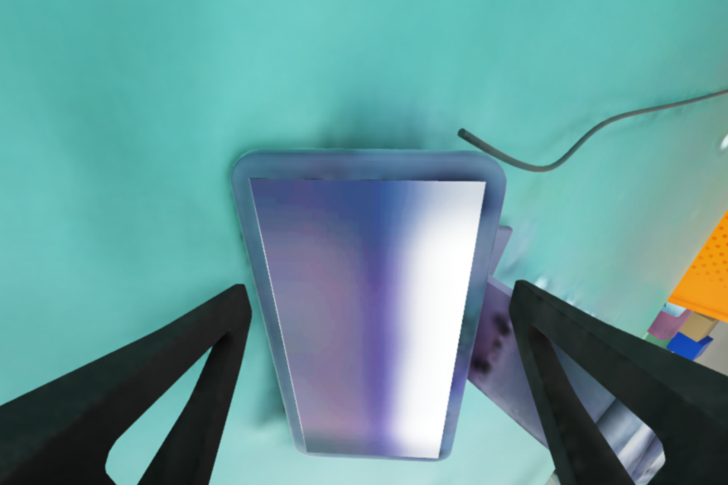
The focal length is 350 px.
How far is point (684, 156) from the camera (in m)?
0.274
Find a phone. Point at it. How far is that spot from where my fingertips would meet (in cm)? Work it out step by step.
Where the fingertips would meet: pixel (380, 296), depth: about 11.8 cm
Phone: pixel (409, 302), depth: about 12.4 cm
Ahead = object depth - fingertip depth = 12.4 - 11.8 = 0.6 cm
Right of the fingertips: about 1.0 cm
Down from the fingertips: about 0.3 cm
Distance = sqrt(ahead^2 + right^2 + down^2) = sqrt(0.6^2 + 1.0^2 + 0.3^2) = 1.2 cm
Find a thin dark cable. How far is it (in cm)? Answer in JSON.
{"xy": [486, 147], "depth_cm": 11.4}
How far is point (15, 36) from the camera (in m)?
0.074
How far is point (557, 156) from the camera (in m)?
0.190
